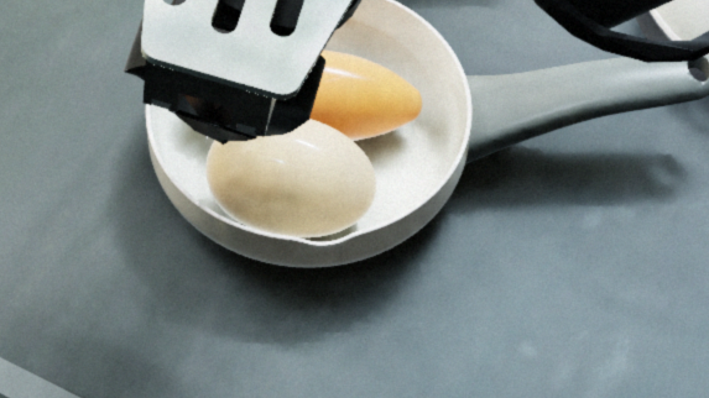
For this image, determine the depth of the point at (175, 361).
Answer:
627 mm
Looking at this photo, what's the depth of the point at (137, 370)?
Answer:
625 mm
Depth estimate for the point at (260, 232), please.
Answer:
619 mm
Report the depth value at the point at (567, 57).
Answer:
710 mm
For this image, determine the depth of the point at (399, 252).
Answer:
655 mm
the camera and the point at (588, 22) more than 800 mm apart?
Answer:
No
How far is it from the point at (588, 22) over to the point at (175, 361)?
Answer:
221 mm
